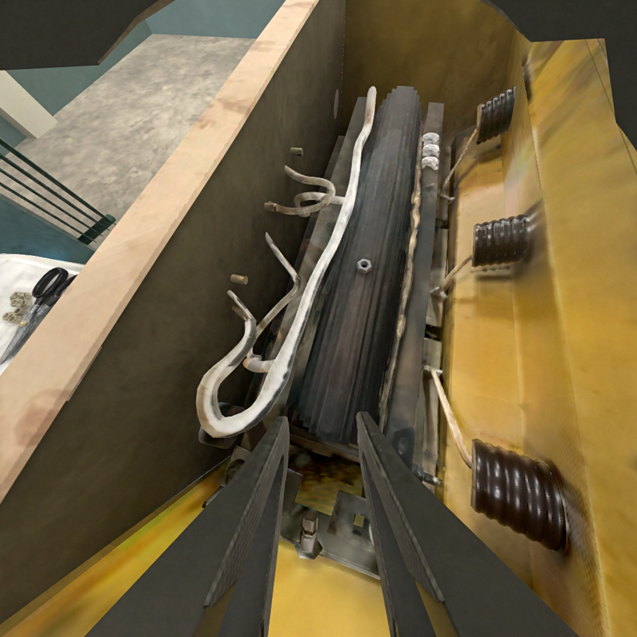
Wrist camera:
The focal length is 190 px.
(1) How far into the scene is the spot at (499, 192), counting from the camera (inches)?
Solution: 15.4
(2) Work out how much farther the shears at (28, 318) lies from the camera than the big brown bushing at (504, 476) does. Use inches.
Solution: 8.5
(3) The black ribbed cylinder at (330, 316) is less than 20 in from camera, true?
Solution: Yes
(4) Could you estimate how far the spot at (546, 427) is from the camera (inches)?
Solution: 7.5
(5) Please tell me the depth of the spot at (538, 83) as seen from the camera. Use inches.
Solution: 10.4
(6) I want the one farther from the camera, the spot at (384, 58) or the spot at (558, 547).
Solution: spot at (384, 58)
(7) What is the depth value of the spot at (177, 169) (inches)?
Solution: 6.0
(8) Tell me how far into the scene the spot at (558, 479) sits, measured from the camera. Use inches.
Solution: 6.6
